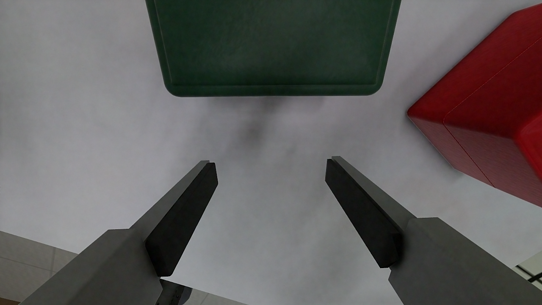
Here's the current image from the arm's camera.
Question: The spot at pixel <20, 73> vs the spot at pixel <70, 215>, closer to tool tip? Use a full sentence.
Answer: For the spot at pixel <20, 73> versus the spot at pixel <70, 215>, the item nearer the tool tip is the spot at pixel <20, 73>.

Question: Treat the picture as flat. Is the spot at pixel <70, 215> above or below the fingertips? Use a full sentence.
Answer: In the picture, the spot at pixel <70, 215> is below the fingertips.

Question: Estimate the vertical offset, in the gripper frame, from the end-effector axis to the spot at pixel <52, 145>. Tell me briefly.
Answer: The gripper should go 1.5 centimetres down.

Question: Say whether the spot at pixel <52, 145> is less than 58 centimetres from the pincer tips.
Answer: Yes.

